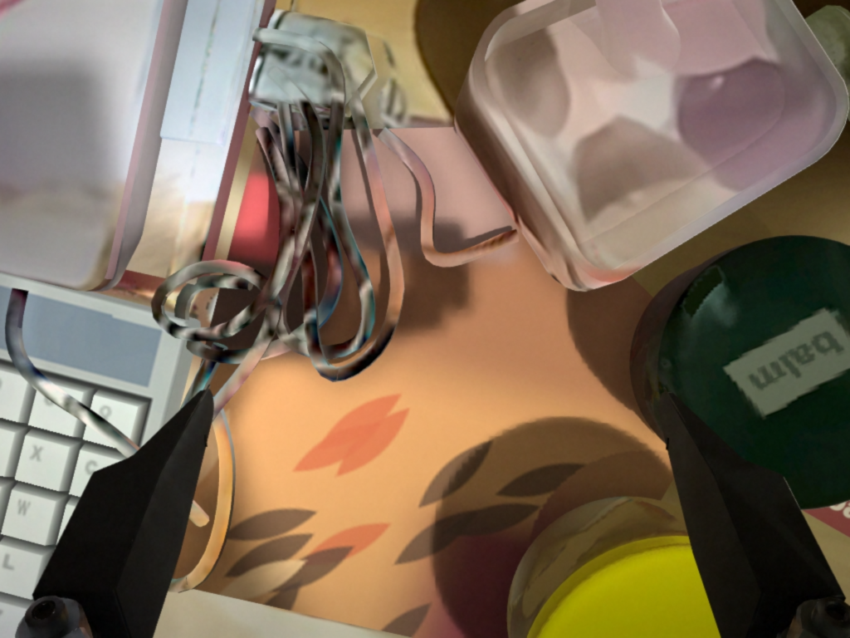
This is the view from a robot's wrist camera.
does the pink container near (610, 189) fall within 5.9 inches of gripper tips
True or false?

true

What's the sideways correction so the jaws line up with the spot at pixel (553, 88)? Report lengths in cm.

3.9 centimeters right

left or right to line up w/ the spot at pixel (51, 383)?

left

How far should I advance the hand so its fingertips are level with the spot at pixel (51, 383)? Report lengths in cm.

6.0 centimeters

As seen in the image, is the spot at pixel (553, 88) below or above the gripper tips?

above

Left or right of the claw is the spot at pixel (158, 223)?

left

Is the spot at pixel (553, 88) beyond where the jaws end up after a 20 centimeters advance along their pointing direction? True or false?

false

